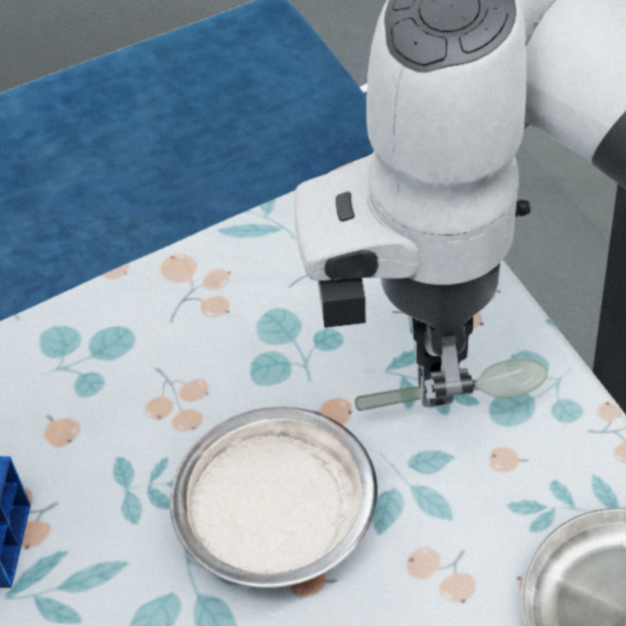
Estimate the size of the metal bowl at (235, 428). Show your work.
Physical span ~ 13.6 cm
Edge pixels: (170, 497), (377, 497)
Apparent span = 377 - 170 = 207 px
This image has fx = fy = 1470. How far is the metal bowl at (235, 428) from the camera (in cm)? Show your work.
Depth = focal length * physical span / apparent span = 1470 * 13.6 / 207 = 96.6 cm
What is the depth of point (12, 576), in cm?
96.9
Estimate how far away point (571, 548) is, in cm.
97.7
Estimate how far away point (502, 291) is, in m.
1.125
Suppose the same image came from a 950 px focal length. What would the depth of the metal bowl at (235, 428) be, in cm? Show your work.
Depth = focal length * physical span / apparent span = 950 * 13.6 / 207 = 62.4 cm
